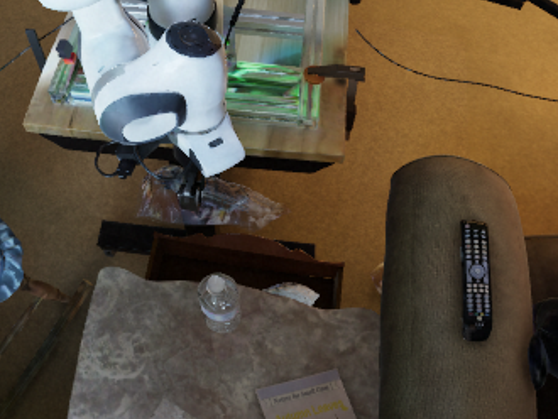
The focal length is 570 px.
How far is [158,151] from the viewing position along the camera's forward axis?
107.0 centimetres

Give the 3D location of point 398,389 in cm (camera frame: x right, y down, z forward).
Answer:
(18.0, 29.7, 88.9)

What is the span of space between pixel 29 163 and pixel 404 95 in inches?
51.79

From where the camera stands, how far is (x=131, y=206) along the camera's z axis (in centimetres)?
171.8

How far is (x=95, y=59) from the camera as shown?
0.683 m

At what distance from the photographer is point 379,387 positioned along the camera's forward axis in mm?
960

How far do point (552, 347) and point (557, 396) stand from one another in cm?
33.2

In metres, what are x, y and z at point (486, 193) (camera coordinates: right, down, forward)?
(0.382, -0.025, 1.010)

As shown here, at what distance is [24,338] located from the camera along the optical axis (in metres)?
1.518

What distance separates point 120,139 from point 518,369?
0.702 metres

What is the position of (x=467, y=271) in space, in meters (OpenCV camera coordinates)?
(0.305, 0.107, 0.903)

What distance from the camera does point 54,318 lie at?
1552 millimetres

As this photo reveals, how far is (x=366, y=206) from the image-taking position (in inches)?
69.25

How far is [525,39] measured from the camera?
7.026 ft

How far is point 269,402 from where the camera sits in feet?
3.162
